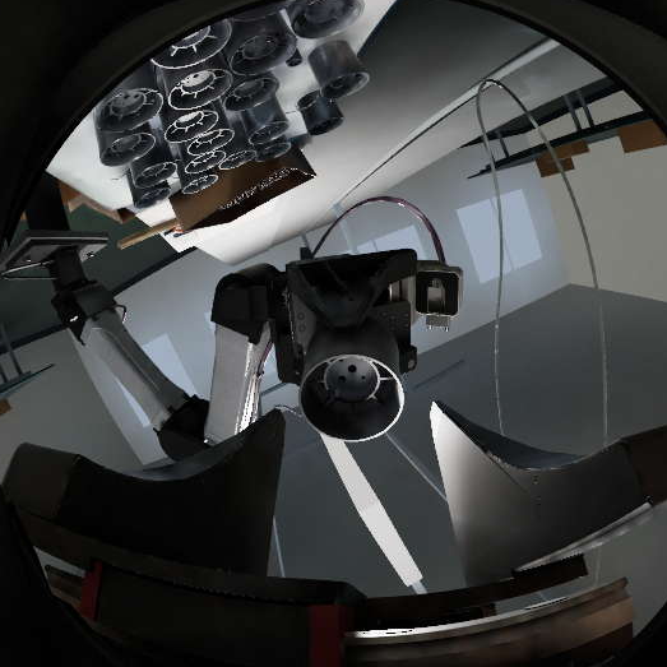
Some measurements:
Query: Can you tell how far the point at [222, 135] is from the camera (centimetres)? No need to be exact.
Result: Somewhere near 34 cm.
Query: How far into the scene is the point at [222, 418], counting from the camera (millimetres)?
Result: I'd say 420 mm.
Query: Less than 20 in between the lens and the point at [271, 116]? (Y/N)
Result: Y
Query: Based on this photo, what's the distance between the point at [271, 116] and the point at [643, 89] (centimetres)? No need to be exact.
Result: Straight line: 43 cm.
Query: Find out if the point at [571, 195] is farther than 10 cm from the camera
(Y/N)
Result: Y
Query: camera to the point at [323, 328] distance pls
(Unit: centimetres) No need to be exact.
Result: Looks like 20 cm.
